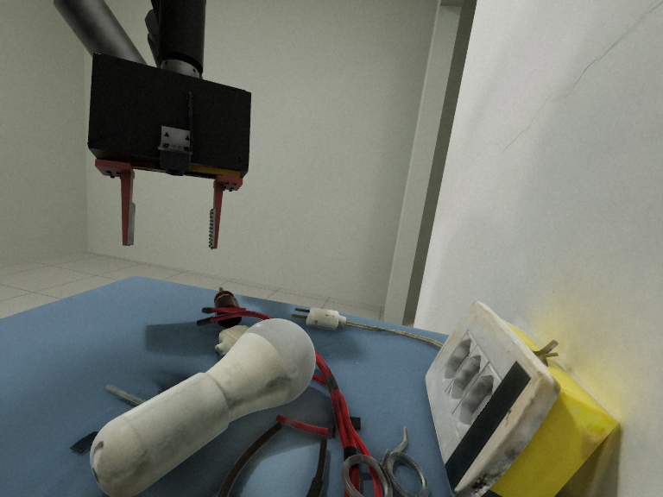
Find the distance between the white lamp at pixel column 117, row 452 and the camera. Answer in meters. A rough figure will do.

0.14 m

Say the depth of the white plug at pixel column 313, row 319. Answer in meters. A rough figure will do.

0.35 m

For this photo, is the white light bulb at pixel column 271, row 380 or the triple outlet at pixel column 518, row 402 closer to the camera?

The triple outlet

